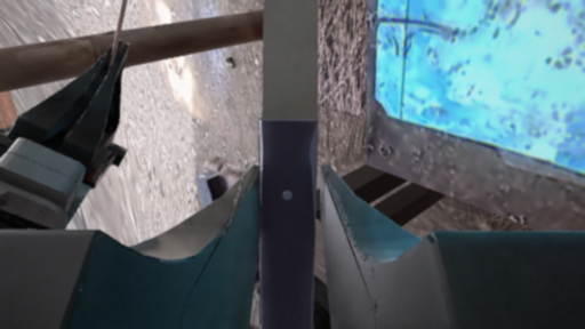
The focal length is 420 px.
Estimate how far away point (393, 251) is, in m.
0.071
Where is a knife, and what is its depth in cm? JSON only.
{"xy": [283, 232], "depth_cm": 14.5}
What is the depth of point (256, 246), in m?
0.137
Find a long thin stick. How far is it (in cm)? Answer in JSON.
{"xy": [114, 45], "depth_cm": 33.7}
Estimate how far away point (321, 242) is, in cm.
54.7
